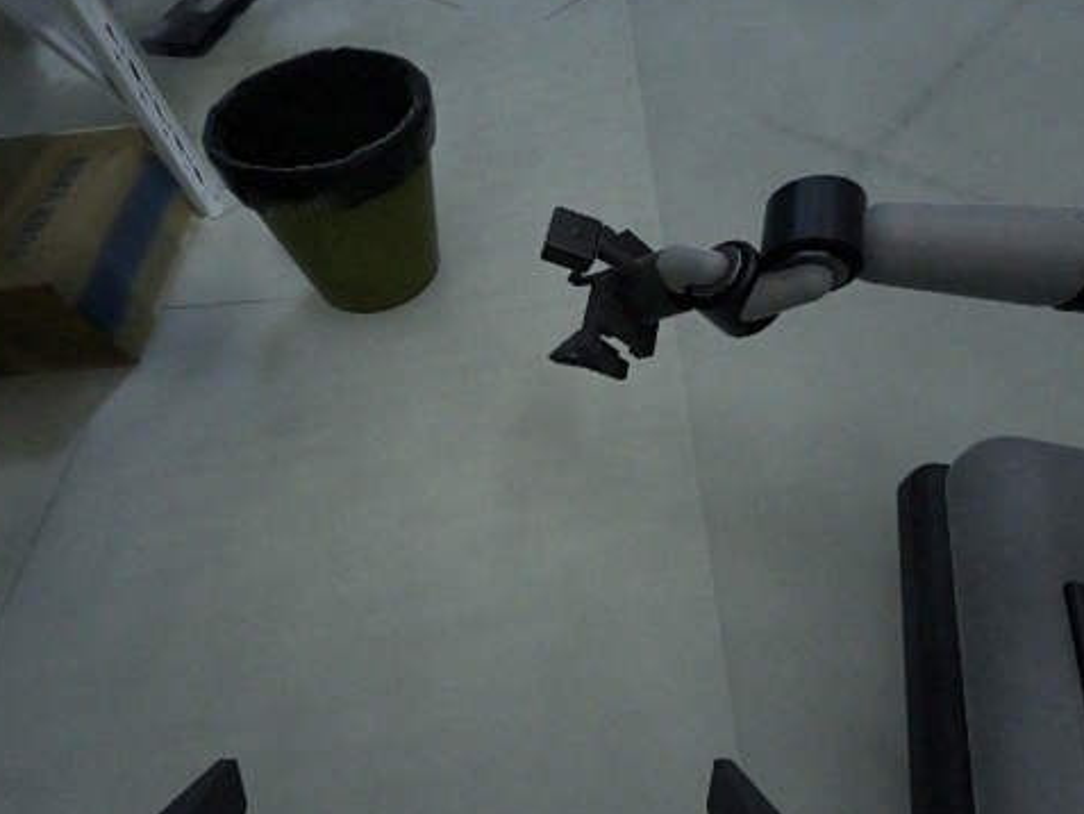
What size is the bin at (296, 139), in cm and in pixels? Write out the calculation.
Real size ≈ 33.7 cm
Edge pixels: (316, 50), (324, 299)
Apparent size = √((324 − 316)² + (299 − 50)²) = 249 px
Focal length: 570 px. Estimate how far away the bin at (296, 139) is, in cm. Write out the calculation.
Depth = focal length × real size / apparent size = 570 × 33.7 / 249 = 77.1 cm
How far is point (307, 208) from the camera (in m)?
0.67
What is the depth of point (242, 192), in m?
0.67
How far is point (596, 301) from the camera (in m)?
0.51
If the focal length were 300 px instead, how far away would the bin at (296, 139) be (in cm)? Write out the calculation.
Depth = focal length × real size / apparent size = 300 × 33.7 / 249 = 40.6 cm
